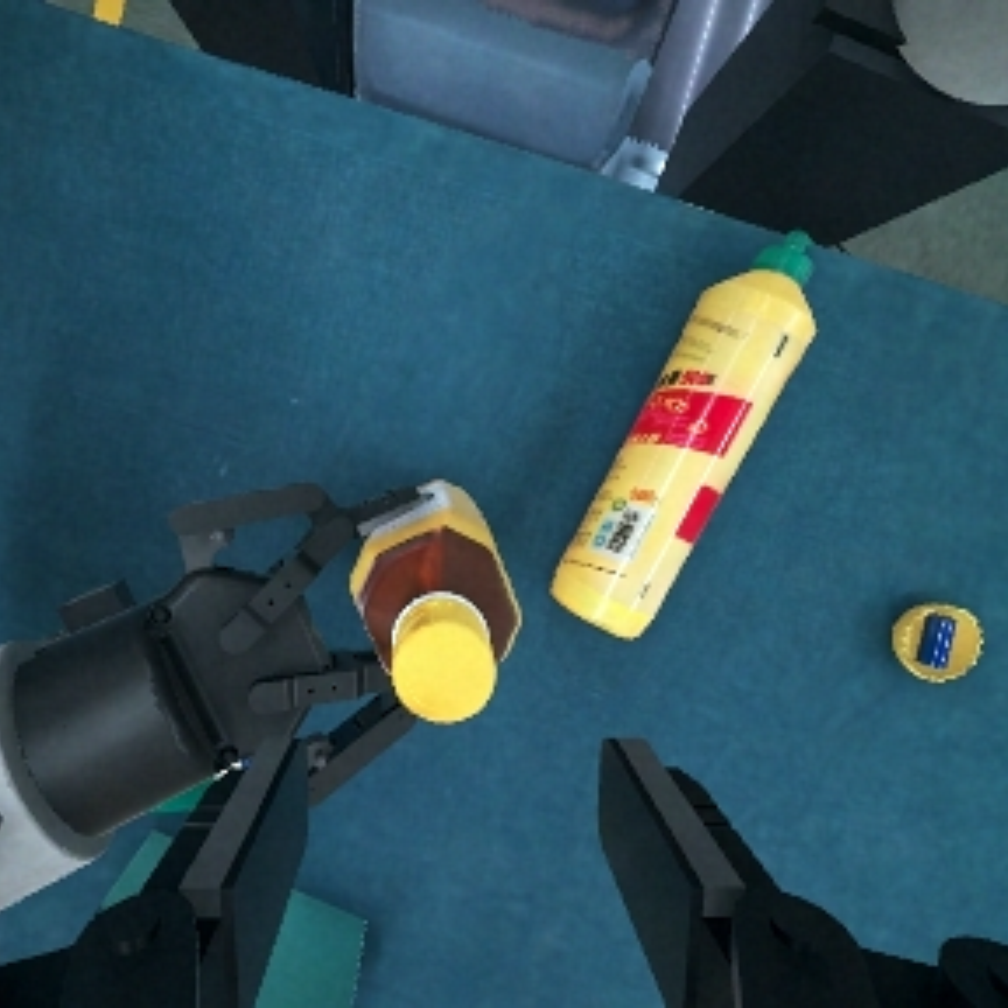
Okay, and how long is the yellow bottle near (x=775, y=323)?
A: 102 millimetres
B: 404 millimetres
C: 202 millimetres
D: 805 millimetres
C
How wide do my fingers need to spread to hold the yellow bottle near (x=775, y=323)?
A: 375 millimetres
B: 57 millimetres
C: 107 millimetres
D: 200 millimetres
B
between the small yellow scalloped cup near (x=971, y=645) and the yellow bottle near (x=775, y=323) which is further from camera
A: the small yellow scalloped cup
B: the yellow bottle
A
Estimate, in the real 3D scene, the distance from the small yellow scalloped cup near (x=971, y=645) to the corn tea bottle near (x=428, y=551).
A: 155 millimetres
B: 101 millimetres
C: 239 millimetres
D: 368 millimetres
D
